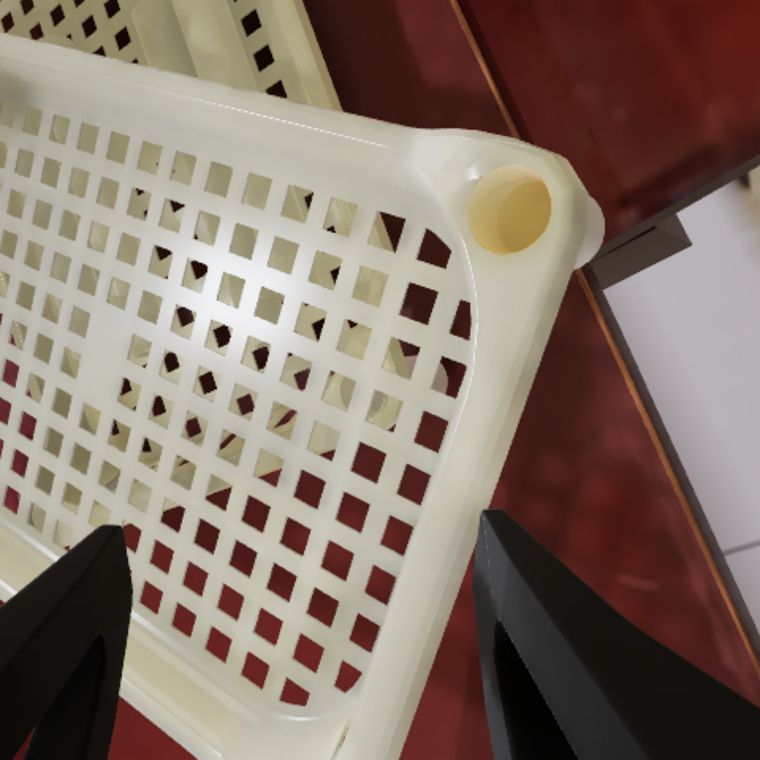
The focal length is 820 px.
Of pixel (230, 716) and the cream basket @ (516, 265), the one closer to the gripper's fingertips is the cream basket @ (516, 265).
